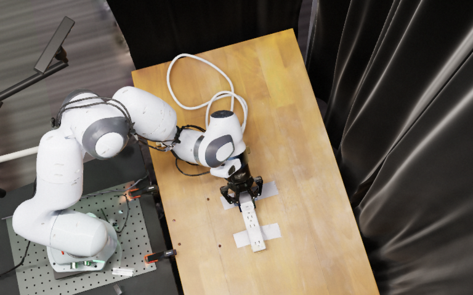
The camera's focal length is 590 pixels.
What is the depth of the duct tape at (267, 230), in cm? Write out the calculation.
Actual size ~ 15.1 cm
Edges: (234, 240), (279, 228)
Size in pixels = sqrt((279 - 234)**2 + (240 - 228)**2) = 47 px
Distance from the camera = focal length * actual size / size in pixels = 590 * 15.1 / 47 = 189.6 cm
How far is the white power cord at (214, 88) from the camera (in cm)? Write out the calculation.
Actual size ~ 15.6 cm
Edges: (197, 108), (227, 75)
Size in pixels = sqrt((227 - 197)**2 + (108 - 75)**2) = 45 px
Distance from the camera = focal length * actual size / size in pixels = 590 * 15.6 / 45 = 204.5 cm
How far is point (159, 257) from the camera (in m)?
1.90
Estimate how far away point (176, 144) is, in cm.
173.2
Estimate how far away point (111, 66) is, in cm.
293.2
